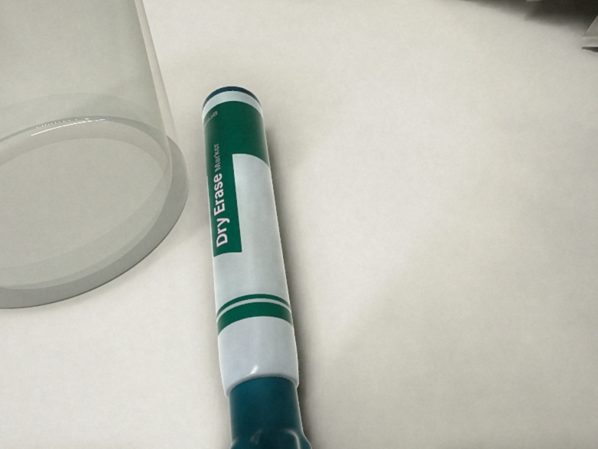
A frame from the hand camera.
The camera sees the spot at pixel (404,93) at a depth of 7.2 inches.
The camera sees the dry erase marker near (232,193) at a depth of 4.9 inches.
The camera sees the spot at pixel (466,164) at a depth of 6.2 inches.
The camera sees the spot at pixel (531,306) at a depth of 4.8 inches.
The camera sees the spot at pixel (117,358) at a depth of 4.6 inches.
The camera sees the spot at pixel (91,382) at a depth of 4.4 inches.
The actual distance between the dry erase marker near (232,193) and the spot at pixel (466,164) is close to 3.1 inches.
Along the camera's viewing axis, the spot at pixel (305,367) is 4.4 inches out.
